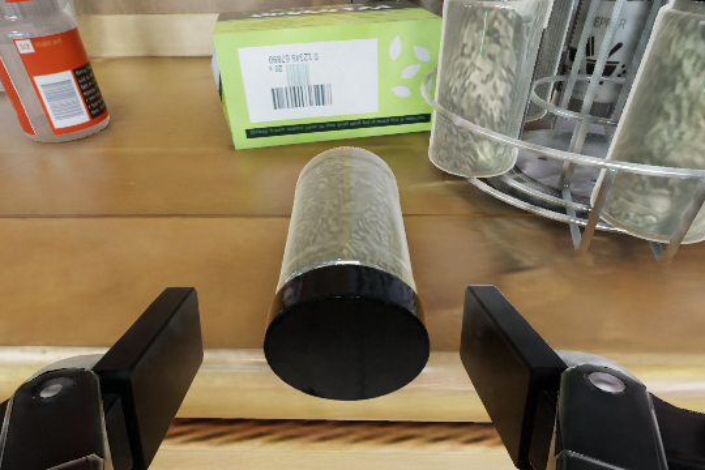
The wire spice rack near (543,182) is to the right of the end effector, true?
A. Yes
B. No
A

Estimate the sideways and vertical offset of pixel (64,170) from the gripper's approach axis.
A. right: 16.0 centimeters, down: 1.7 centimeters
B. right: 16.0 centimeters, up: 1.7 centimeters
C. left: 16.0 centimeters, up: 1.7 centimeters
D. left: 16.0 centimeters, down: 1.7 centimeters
C

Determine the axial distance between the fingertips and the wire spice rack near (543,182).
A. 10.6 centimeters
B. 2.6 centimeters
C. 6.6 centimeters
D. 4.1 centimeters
A

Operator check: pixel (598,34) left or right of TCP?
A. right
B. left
A

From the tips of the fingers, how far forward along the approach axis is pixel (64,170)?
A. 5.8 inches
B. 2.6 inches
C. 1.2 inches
A

